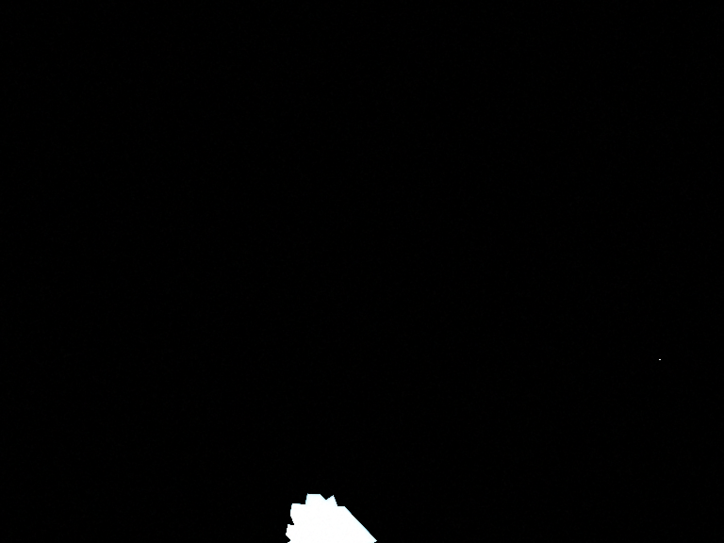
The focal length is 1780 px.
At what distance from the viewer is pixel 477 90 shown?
8.376 feet

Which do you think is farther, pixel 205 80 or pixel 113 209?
pixel 113 209

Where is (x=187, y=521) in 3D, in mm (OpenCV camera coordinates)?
(-309, 443, 3154)

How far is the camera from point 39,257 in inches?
122.07

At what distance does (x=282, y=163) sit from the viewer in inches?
109.06

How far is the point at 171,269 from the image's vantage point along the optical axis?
9.713 feet

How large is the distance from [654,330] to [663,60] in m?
0.399

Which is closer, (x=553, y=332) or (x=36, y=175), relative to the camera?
(x=553, y=332)

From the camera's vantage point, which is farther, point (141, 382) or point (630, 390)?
point (141, 382)

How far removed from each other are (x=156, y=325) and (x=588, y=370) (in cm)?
79.0

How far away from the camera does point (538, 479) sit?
2.745m

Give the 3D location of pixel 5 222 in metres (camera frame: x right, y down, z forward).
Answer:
(-0.622, -0.085, 3.111)

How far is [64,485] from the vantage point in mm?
3276

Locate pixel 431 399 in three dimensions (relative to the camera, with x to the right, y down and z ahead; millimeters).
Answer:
(108, 200, 2792)

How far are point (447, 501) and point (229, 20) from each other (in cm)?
83.3

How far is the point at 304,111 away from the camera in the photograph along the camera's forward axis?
271.5 cm

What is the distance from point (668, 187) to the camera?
8.069 ft

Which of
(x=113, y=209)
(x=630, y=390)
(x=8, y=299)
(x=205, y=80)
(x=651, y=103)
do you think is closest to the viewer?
(x=651, y=103)

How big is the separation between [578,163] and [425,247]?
0.980 ft

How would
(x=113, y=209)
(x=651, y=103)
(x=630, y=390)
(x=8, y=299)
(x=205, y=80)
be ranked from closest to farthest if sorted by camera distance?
(x=651, y=103)
(x=630, y=390)
(x=205, y=80)
(x=113, y=209)
(x=8, y=299)

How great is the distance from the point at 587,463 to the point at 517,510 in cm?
16.2

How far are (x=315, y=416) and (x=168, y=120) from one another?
0.537 meters

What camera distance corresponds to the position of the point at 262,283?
9.433 feet
